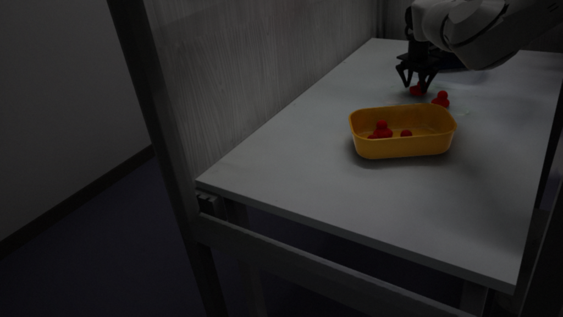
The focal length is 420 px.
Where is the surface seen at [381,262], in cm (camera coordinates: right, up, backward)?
(40.3, -41.9, -170.0)

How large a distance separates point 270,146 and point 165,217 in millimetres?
1166

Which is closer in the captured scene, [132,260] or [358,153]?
[358,153]

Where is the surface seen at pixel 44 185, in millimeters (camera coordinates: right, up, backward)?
(-1161, -131, -2062)

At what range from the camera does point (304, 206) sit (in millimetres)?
889

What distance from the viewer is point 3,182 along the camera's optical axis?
74.70 inches

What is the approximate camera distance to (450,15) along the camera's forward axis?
797 mm

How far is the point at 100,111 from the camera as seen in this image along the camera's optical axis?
7.324 feet

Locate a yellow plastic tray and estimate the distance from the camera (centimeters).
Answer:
[436, 127], 108.3 centimeters

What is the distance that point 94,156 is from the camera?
226.2 centimetres

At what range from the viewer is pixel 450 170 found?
938mm

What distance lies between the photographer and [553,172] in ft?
6.77

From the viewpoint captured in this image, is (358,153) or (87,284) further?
(87,284)

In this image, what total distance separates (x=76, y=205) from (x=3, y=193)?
1.222 feet

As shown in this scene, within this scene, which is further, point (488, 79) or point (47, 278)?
point (47, 278)

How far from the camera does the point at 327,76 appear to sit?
1.47 meters

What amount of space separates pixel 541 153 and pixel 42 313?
1803 mm

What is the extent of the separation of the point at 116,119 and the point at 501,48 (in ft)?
6.78
